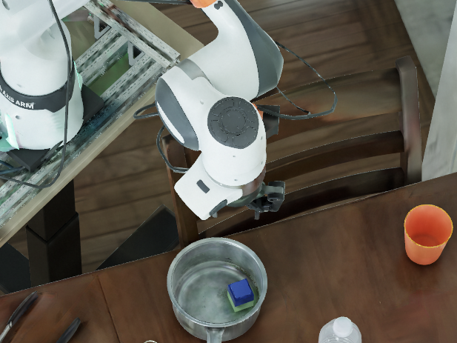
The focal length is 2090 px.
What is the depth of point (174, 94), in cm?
279.7
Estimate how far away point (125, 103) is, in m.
3.405
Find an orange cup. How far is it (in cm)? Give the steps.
Pixel: (427, 238)
Endpoints: (428, 204), (428, 264)
Apparent span = 264 − 204 = 60 px
Physical span ≈ 9.9 cm
Distance = focal length × physical span / apparent span = 2090 × 9.9 / 60 = 344.9 cm
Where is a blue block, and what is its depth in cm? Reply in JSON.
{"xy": [237, 293], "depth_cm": 324.8}
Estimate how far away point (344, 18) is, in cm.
447.1
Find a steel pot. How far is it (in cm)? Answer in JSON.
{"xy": [207, 314], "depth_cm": 327.6}
